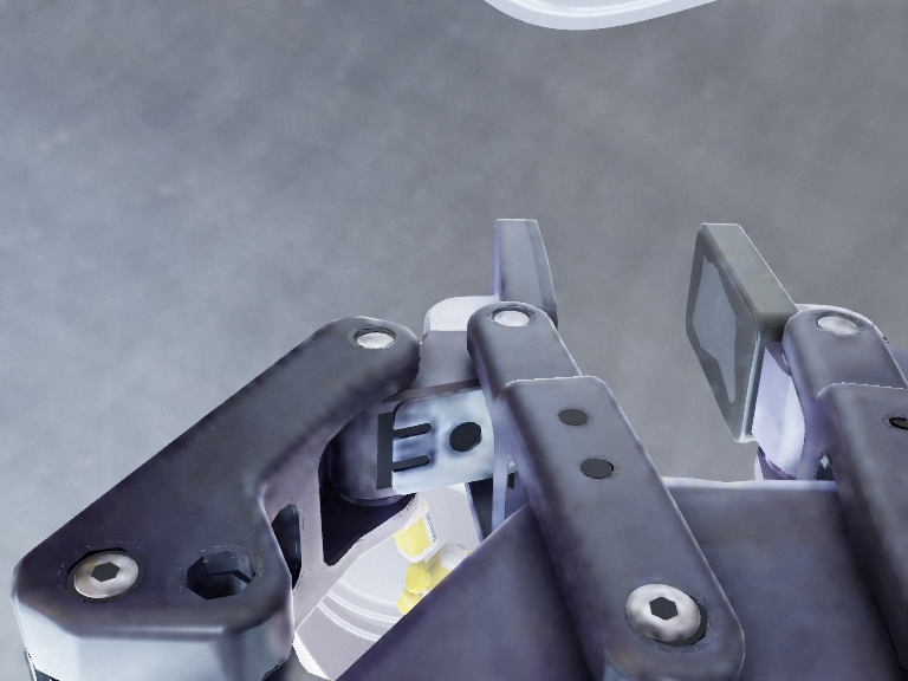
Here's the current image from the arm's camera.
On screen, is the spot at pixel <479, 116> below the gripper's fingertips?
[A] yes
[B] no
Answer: B
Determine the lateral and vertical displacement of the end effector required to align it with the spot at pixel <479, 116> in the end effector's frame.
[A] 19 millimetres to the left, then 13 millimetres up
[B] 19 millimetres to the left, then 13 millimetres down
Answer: B
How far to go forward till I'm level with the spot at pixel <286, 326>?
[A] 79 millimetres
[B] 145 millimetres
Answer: B
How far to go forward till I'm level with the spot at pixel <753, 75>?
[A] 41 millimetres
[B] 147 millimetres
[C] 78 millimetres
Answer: B
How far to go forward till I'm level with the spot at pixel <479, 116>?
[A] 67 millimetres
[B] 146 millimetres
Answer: B
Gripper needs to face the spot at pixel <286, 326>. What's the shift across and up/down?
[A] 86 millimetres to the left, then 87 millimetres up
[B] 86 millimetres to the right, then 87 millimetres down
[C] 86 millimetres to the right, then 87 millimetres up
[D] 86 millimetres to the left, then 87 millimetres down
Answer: D
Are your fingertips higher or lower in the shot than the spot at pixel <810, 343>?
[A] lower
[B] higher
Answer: B
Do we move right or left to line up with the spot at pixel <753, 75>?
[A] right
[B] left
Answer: A
